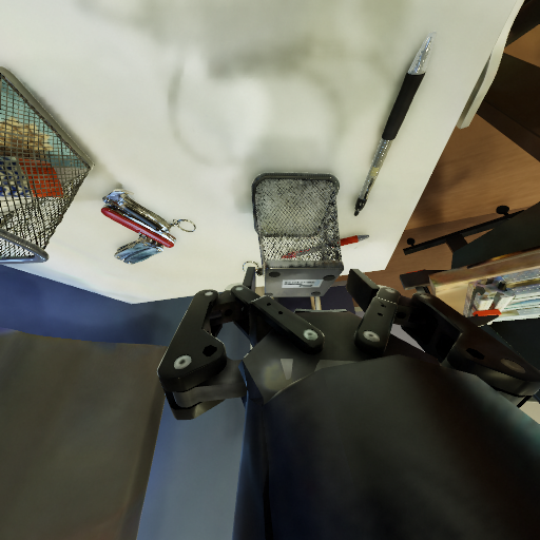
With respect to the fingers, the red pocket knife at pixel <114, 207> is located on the left.
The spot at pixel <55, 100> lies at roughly 133 millimetres from the camera.
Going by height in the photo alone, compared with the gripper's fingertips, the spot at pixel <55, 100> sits higher.
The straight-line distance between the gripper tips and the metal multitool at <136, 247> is 263 millimetres.
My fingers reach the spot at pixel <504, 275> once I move 365 millimetres right, 54 millimetres down and 104 millimetres forward.
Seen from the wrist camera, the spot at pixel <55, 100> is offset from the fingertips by 196 millimetres left.
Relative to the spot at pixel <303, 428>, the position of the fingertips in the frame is higher.
